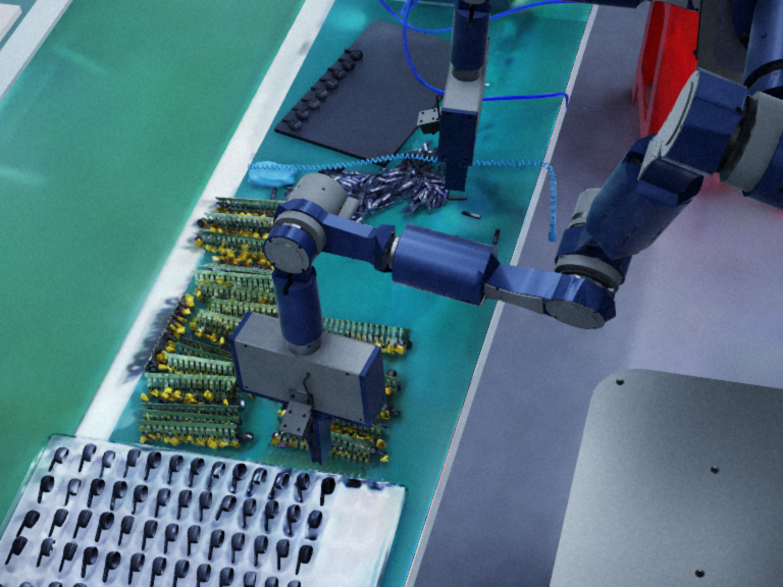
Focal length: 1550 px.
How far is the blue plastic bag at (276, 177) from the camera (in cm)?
212.3
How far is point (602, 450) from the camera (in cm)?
222.9
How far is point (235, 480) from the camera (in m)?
1.777
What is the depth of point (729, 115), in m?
1.147
